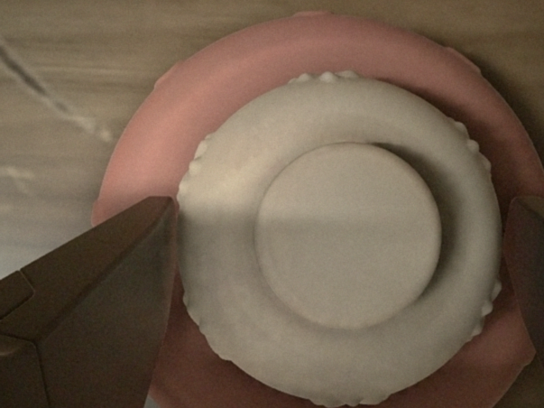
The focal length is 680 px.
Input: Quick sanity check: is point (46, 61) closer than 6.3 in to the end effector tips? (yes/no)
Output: Yes.
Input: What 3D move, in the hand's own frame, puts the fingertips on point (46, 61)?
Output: Left by 2.3 in, up by 0.7 in and forward by 1.4 in.
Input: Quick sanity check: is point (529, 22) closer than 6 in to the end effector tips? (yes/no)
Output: Yes.
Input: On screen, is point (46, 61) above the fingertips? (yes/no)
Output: Yes.
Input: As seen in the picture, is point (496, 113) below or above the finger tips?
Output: Above.
